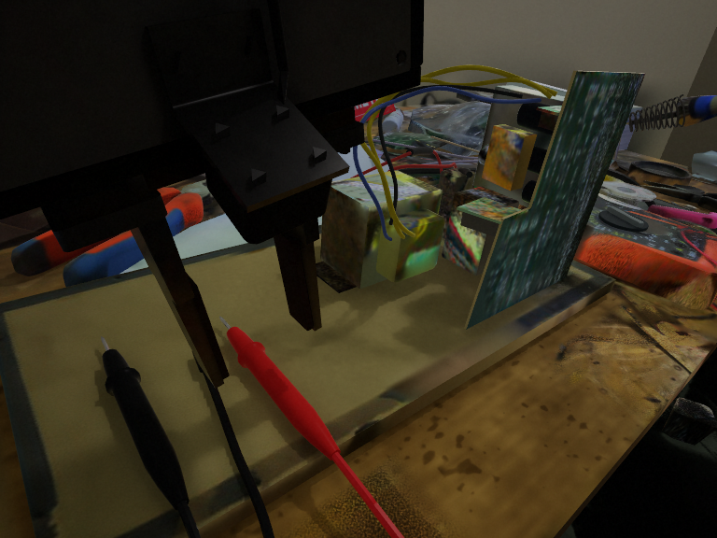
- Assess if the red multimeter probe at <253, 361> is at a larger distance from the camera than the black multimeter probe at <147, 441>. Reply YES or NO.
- YES
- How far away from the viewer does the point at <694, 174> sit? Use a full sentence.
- From the viewpoint of this photo, the point at <694, 174> is 651 mm away.
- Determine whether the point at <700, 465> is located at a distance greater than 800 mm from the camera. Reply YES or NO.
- NO
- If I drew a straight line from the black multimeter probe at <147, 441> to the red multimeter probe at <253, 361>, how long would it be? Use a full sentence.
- Going straight from the black multimeter probe at <147, 441> to the red multimeter probe at <253, 361> covers 57 mm.
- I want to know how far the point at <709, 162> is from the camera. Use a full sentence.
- The point at <709, 162> is at a depth of 684 mm.
